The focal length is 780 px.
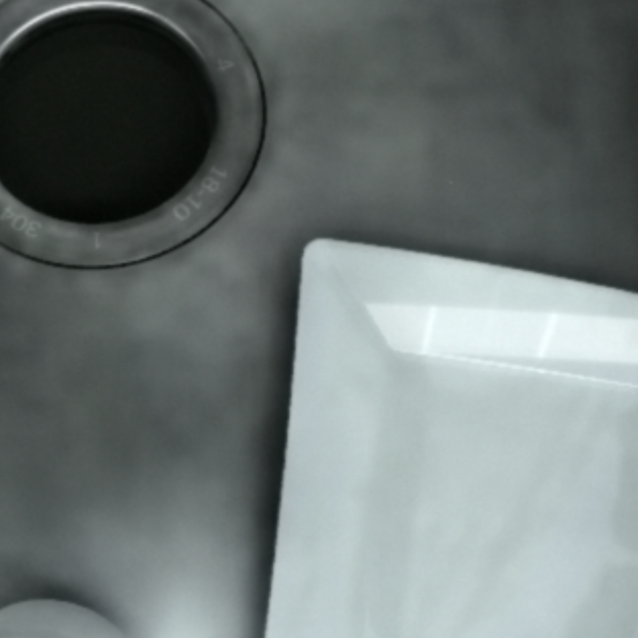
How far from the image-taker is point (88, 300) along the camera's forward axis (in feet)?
0.79

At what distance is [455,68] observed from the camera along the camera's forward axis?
0.28 meters

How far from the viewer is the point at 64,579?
22.5 centimetres

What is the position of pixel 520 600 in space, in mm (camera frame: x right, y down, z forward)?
(72, 93, 250)

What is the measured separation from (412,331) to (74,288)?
0.361ft

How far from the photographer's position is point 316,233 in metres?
0.26

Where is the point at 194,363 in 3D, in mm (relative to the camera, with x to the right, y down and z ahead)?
(-40, 14, 245)

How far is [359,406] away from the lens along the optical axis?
9.59 inches

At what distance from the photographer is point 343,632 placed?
0.760ft

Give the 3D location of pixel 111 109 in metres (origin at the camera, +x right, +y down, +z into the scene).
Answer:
(-0.077, -0.083, 0.286)

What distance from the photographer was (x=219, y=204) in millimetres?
256

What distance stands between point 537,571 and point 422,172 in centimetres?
14.3

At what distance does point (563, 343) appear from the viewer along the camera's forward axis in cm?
26.2

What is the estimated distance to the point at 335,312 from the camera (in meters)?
0.24
